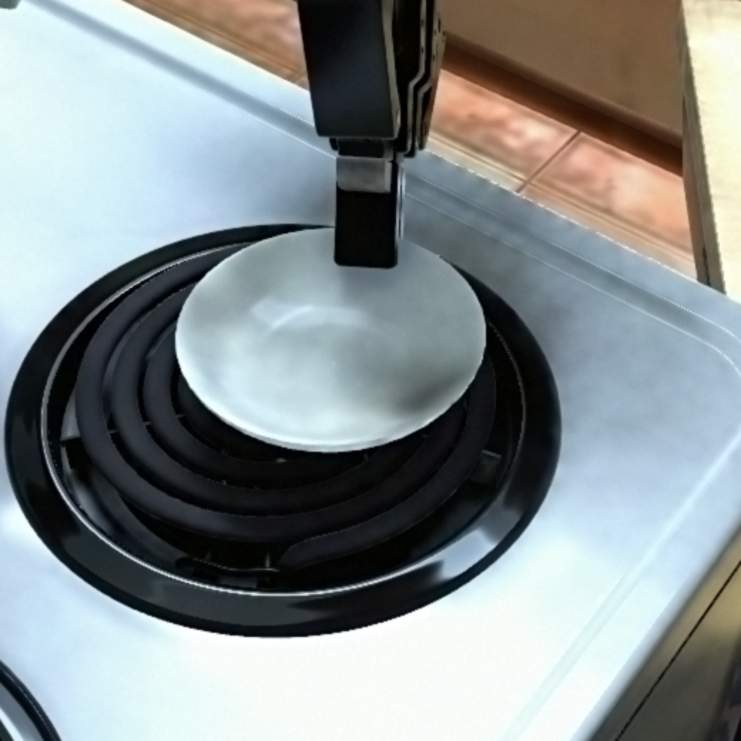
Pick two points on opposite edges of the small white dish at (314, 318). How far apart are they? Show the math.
Real size ~ 10.3 cm
Edges: (175, 339), (485, 339)
Size in pixels = 485 - 175 = 310 px
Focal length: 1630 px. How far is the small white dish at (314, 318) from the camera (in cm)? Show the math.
Distance from the camera = focal length * real size / size in pixels = 1630 * 10.3 / 310 = 54.2 cm
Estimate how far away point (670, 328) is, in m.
0.625
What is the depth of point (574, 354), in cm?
61.1
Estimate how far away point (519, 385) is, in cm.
59.0
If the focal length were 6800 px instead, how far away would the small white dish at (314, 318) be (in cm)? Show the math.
Distance from the camera = focal length * real size / size in pixels = 6800 * 10.3 / 310 = 225.9 cm
